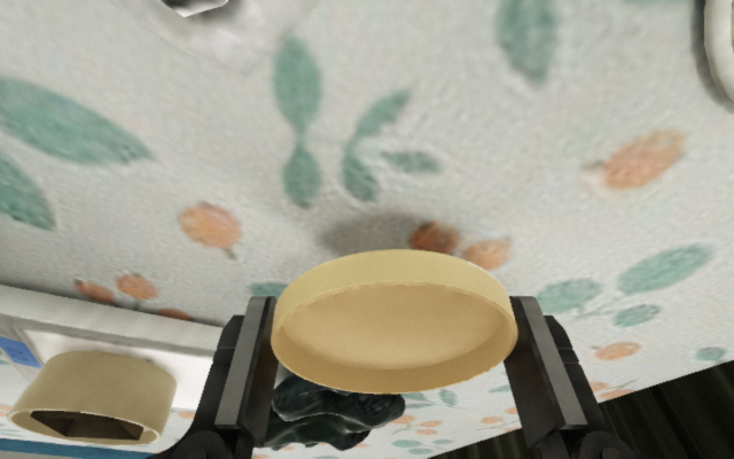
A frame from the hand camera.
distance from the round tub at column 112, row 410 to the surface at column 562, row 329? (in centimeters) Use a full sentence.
The actual distance between the round tub at column 112, row 410 and the surface at column 562, row 329 is close to 19.4 cm.
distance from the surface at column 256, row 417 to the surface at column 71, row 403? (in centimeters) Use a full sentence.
The actual distance between the surface at column 256, row 417 and the surface at column 71, row 403 is close to 12.6 cm.
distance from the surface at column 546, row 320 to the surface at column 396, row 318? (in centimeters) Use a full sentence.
The actual distance between the surface at column 546, row 320 and the surface at column 396, row 318 is close to 4.5 cm.
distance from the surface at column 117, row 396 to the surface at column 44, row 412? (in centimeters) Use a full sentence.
The actual distance between the surface at column 117, row 396 and the surface at column 44, row 412 is close to 3.4 cm.
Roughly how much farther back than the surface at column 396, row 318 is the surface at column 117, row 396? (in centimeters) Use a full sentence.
With the surface at column 396, row 318 set to zero depth, the surface at column 117, row 396 sits at 5.5 cm.
